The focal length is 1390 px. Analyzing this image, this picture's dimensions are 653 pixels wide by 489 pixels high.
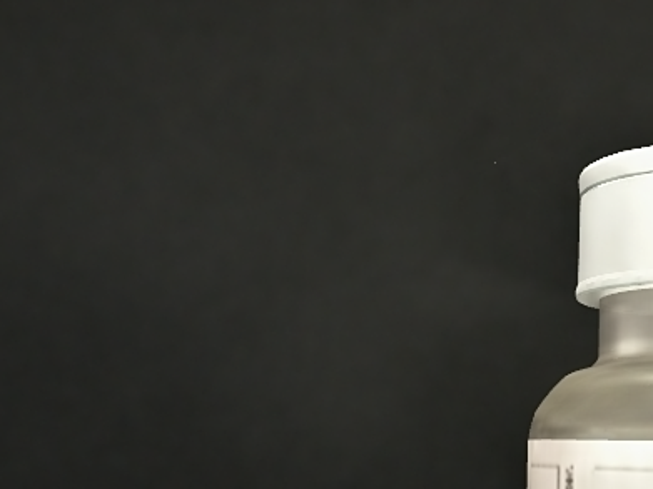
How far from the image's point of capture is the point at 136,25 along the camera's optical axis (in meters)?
0.185

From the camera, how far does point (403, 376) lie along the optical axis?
0.177m

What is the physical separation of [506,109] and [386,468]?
49mm

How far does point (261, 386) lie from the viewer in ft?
0.583

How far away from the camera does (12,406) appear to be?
179mm

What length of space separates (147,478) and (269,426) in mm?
16

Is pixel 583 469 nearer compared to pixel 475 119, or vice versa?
pixel 583 469

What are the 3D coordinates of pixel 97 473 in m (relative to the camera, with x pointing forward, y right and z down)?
(0.177, -0.029, 0.029)

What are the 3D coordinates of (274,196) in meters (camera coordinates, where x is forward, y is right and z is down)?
(0.181, -0.007, -0.006)

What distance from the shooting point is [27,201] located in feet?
0.598

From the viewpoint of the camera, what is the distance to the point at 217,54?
184mm

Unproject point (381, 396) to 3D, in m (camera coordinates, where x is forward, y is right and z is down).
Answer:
(0.177, 0.007, 0.019)

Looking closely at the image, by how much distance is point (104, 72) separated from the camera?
7.26 inches

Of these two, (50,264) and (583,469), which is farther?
(50,264)

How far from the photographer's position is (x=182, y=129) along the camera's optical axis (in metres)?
0.183

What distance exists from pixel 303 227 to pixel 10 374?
0.135ft

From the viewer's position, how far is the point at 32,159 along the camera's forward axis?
0.601 ft

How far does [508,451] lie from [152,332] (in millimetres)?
48

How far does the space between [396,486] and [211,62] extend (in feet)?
0.197

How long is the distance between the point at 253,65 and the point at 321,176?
0.017 meters
